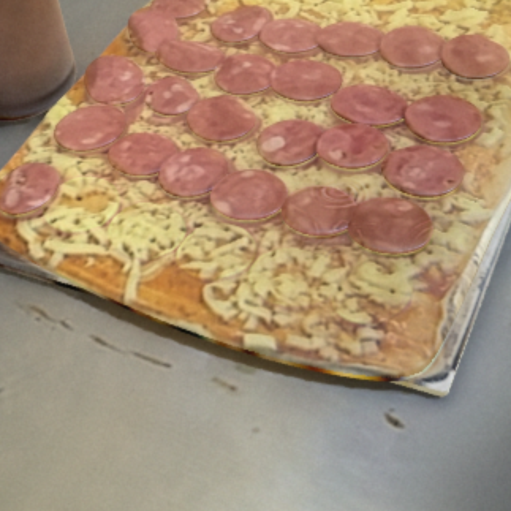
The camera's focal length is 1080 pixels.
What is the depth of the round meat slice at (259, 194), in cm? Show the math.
Real size ≈ 3.6 cm
Endpoints: (210, 194), (287, 194)
Apparent size = 287 - 210 = 77 px
Depth = focal length · real size / apparent size = 1080 · 3.6 / 77 = 50.5 cm
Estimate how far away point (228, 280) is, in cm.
46.7
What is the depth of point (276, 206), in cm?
49.6
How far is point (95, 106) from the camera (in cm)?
56.3
